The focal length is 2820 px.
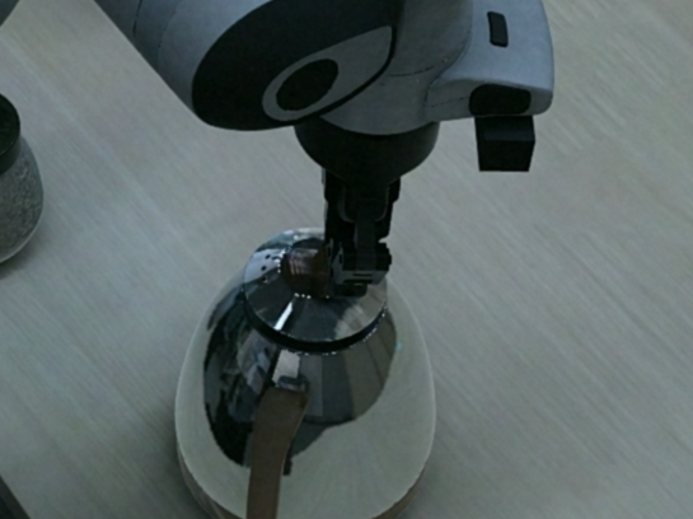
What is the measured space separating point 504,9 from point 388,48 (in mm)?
126

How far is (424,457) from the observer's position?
163.6cm

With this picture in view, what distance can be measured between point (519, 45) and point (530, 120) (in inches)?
1.49

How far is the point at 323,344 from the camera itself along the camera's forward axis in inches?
67.08

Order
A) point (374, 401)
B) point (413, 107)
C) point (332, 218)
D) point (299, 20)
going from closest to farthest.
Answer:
point (299, 20) → point (413, 107) → point (332, 218) → point (374, 401)

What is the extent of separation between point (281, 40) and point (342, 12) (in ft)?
0.106

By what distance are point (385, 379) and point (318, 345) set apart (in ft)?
0.467

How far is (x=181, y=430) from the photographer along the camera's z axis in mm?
1631

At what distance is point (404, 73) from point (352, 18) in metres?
0.092

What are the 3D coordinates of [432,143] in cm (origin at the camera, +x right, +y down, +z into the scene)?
(4.4, -5.9, 142.3)

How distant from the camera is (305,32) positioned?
1.241 metres

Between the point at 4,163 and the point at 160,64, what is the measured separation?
440 millimetres

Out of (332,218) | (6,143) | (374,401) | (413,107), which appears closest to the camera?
(413,107)

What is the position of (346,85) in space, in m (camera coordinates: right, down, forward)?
(0.000, -0.079, 1.283)

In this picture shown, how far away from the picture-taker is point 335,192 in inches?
57.17

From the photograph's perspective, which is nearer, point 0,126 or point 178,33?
point 178,33

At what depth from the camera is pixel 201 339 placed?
1.594m

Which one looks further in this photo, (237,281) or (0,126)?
(0,126)

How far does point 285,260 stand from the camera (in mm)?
1550

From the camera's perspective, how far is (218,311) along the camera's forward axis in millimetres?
1583

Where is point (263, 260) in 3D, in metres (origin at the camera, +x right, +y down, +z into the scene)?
(-0.046, 0.000, 1.558)

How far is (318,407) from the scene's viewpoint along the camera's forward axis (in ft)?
5.101
